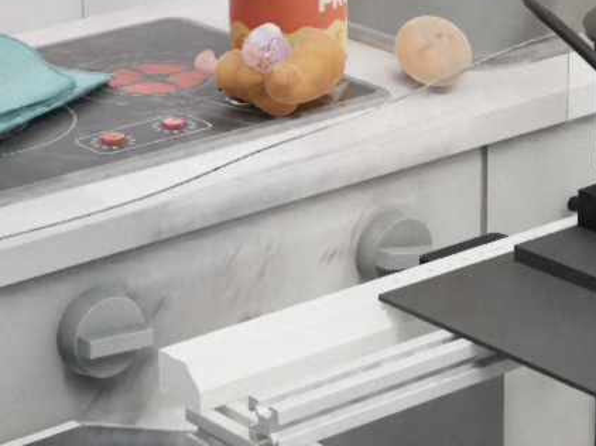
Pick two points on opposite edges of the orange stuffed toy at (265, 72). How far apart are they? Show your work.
True size ≈ 6.3 cm
Endpoints: (226, 91), (338, 40)
Size in pixels = sqrt((338 - 226)^2 + (91 - 40)^2) = 123 px
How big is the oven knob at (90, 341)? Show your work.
True size ≈ 4.2 cm
Endpoints: (65, 364), (134, 303)
Size in pixels = sqrt((134 - 65)^2 + (364 - 303)^2) = 92 px
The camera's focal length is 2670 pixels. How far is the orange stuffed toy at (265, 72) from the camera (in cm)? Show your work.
Distance = focal length * true size / size in pixels = 2670 * 6.3 / 123 = 136.8 cm
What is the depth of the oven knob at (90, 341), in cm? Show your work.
Distance = focal length * true size / size in pixels = 2670 * 4.2 / 92 = 121.9 cm
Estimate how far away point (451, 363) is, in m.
1.120
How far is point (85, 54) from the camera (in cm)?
145.5
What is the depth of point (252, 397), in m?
1.073
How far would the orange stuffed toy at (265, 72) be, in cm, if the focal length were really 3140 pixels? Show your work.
Distance = focal length * true size / size in pixels = 3140 * 6.3 / 123 = 160.8 cm
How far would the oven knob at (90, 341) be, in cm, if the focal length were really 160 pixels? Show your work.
Distance = focal length * true size / size in pixels = 160 * 4.2 / 92 = 7.3 cm
